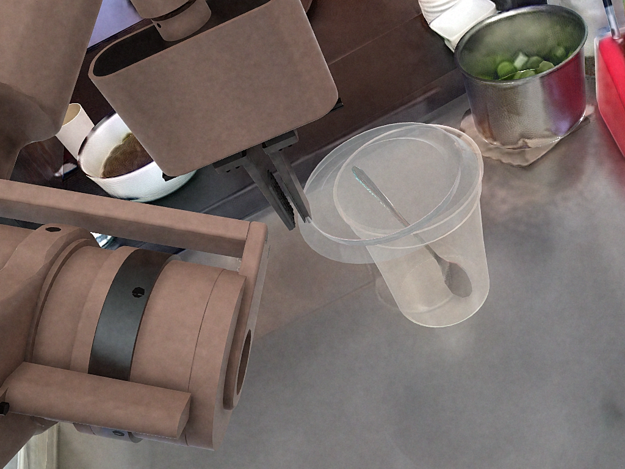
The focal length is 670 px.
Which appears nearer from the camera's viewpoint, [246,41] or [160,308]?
[160,308]

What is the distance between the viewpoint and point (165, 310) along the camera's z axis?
222 mm

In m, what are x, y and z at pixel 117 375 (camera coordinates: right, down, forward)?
(-0.063, 0.045, 0.215)

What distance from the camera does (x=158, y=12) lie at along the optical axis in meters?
0.42

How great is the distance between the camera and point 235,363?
9.09 inches

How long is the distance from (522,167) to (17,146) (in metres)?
0.65

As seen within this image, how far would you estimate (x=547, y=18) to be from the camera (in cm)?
84.3

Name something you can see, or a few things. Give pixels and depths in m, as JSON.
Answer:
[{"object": "clear round plastic lid", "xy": [433, 169], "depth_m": 0.550}, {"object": "metal container", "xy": [528, 104], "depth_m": 0.785}]

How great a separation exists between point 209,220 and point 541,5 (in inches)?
28.72

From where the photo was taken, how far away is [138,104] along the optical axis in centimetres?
45.8

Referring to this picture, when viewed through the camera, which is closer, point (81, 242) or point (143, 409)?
point (143, 409)

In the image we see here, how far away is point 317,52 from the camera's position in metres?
0.46

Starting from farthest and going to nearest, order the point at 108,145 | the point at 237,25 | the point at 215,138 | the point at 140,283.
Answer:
the point at 108,145 > the point at 215,138 > the point at 237,25 > the point at 140,283

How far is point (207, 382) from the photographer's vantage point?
0.710 feet

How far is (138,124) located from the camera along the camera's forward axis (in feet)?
1.54

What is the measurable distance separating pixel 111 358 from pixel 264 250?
0.227 ft

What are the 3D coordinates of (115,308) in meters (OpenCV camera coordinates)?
(-0.064, 0.024, 0.219)

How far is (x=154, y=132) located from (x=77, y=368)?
0.939 feet
